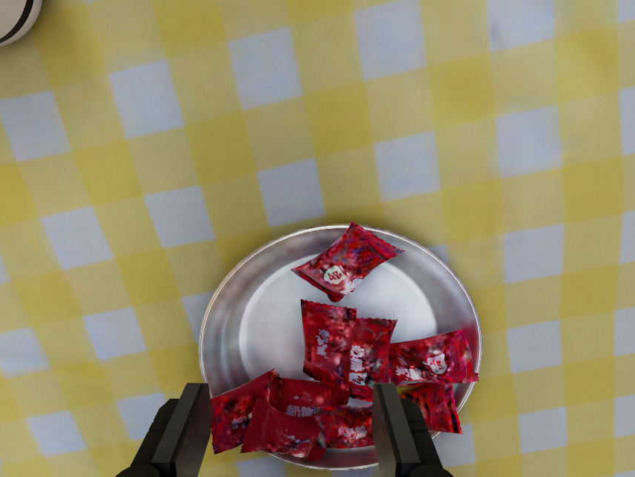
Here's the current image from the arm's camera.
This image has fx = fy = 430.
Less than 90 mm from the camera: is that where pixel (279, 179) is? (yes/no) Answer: No.
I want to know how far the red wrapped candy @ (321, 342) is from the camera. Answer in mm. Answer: 208 mm.
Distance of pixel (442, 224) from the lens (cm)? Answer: 20.6 cm.
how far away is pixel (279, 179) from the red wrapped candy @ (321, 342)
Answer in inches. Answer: 3.2 in.
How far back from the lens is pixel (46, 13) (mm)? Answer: 175 mm.
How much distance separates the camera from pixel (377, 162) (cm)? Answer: 19.6 cm.
